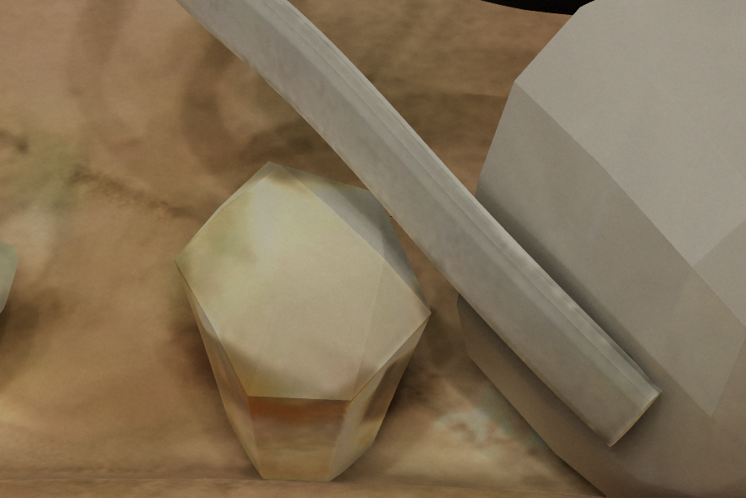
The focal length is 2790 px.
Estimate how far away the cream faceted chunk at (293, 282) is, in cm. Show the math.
Physical size ≈ 5.1 cm
Edge pixels: (248, 179), (366, 449)
Apparent size = √((366 − 248)² + (449 − 179)²) = 295 px
Distance = focal length × physical size / apparent size = 2790 × 5.1 / 295 = 48.2 cm
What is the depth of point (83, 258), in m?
0.53
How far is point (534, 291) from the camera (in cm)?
44.4
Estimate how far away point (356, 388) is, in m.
0.46
